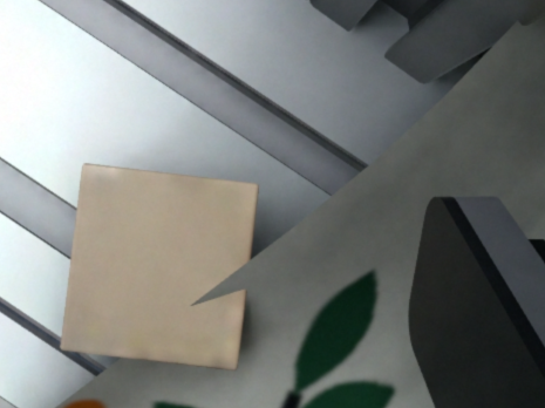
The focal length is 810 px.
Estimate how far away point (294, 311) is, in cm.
13.8
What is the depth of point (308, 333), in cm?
14.3
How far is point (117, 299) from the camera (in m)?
0.13
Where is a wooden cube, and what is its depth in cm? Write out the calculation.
Position in the image: (143, 246)
Edge pixels: (148, 361), (171, 173)
Apparent span = √((171 − 148)² + (361 − 173)²) = 189 px
Physical span ≈ 3.0 cm
Depth = focal length × physical span / apparent span = 810 × 3.0 / 189 = 12.9 cm
